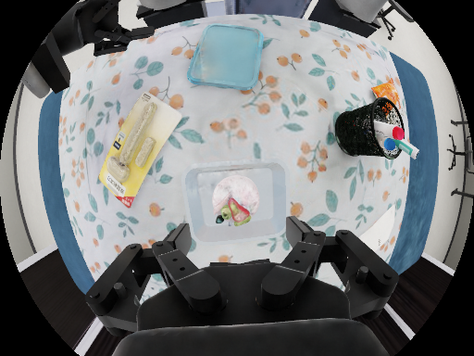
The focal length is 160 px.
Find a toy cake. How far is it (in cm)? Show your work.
Position in the image: (229, 203)
Opposite edges: (235, 174), (235, 225)
Apparent span = 225 - 174 = 51 px
True span ≈ 7.1 cm
Depth = focal length · true span / apparent span = 160 · 7.1 / 51 = 22.3 cm
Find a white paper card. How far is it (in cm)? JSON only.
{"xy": [381, 235], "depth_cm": 27.4}
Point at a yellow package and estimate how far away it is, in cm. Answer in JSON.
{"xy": [127, 172], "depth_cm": 23.8}
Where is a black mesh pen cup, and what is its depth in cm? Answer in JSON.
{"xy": [358, 146], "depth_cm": 19.9}
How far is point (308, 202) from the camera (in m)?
0.26
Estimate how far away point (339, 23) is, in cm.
24.3
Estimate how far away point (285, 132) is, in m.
0.24
